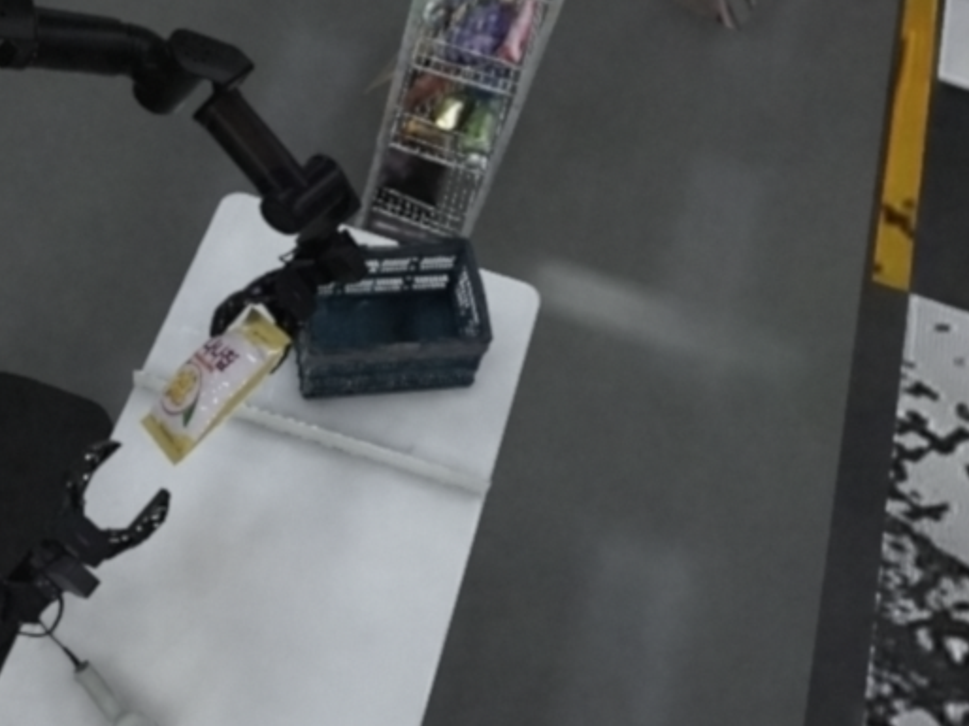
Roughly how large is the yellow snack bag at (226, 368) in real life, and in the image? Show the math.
Physical size ≈ 22.7 cm
Edge pixels: (155, 440), (272, 324)
Apparent size = √((272 - 155)² + (440 - 324)²) = 165 px
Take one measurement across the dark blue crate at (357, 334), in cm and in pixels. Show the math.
Physical size ≈ 24.9 cm
Edge pixels: (386, 245), (397, 393)
Apparent size = √((397 - 386)² + (393 - 245)²) = 148 px
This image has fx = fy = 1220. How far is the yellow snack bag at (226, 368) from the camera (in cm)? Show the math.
Depth = focal length × physical size / apparent size = 1220 × 22.7 / 165 = 167.8 cm
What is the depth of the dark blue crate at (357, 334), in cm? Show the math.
Depth = focal length × physical size / apparent size = 1220 × 24.9 / 148 = 205.3 cm
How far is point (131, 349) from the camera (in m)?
2.90
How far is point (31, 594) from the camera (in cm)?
153.1
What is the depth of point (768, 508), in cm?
287.5
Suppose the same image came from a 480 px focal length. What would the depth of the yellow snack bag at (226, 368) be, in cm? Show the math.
Depth = focal length × physical size / apparent size = 480 × 22.7 / 165 = 66.0 cm
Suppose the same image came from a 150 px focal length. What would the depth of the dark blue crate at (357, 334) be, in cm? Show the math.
Depth = focal length × physical size / apparent size = 150 × 24.9 / 148 = 25.2 cm
